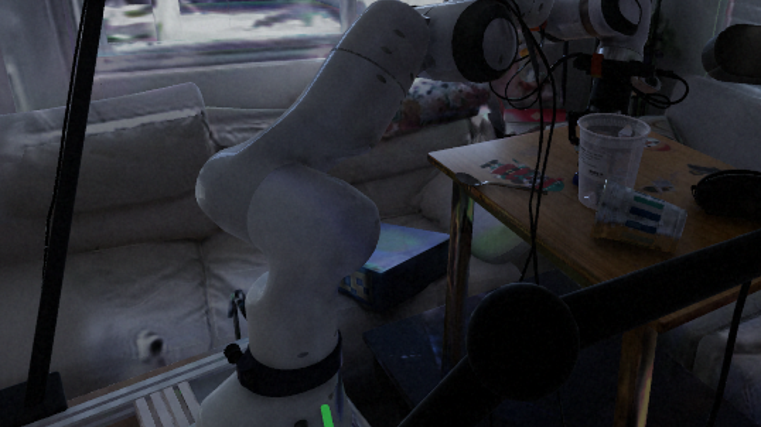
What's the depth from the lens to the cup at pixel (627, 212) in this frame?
Roughly 0.95 metres
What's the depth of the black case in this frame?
Roughly 1.04 metres
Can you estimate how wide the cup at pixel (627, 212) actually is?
Roughly 0.07 metres
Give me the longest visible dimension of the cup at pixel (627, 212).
Roughly 0.12 metres
